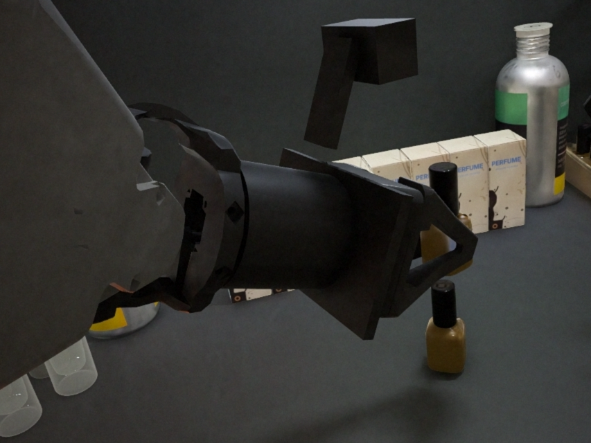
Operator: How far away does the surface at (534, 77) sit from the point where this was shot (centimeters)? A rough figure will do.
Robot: Around 51 centimeters.
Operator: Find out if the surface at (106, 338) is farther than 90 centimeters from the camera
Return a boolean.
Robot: False
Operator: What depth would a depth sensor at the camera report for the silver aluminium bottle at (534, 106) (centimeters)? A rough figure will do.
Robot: Around 52 centimeters.
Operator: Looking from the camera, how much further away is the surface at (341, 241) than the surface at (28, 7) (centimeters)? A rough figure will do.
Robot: Around 14 centimeters.
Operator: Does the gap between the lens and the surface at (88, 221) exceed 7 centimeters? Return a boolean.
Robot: True
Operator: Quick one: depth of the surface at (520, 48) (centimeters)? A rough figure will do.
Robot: Around 52 centimeters.
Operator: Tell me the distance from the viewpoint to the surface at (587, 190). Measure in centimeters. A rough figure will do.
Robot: Around 56 centimeters.
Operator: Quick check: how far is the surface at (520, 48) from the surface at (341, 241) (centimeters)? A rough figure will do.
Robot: Around 39 centimeters.
